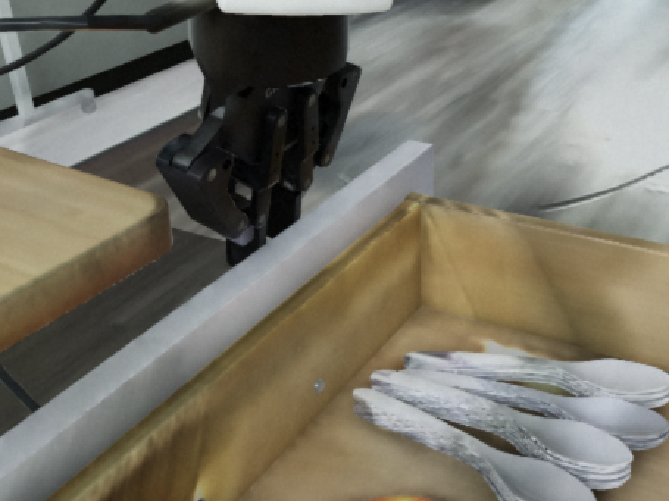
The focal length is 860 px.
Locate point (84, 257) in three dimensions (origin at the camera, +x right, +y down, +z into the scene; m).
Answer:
(-0.091, 0.003, 0.319)

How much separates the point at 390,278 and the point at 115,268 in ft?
0.753

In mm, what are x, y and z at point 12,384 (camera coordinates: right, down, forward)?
(-278, 116, 757)

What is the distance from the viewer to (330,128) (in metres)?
0.469

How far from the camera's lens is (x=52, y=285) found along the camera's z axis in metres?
0.310

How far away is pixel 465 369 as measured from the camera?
496 mm

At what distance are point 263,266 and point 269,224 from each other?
59mm

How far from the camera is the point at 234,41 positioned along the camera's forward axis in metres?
0.367

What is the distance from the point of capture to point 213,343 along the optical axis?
408 mm

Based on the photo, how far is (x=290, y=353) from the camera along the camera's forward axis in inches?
17.54

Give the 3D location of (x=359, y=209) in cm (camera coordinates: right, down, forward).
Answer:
(1.5, -2.4, 50.2)

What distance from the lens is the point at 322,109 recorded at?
0.477 metres

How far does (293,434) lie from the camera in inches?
18.38

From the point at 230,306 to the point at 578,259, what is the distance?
214 millimetres

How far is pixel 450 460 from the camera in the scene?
1.471 ft

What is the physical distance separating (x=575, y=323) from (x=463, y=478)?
0.138 meters
